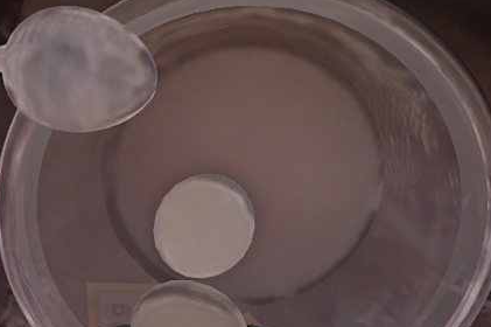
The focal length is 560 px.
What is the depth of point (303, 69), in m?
0.23
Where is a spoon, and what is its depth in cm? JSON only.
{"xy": [57, 46], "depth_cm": 16.9}
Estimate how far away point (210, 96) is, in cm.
24.3
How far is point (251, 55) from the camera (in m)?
0.23
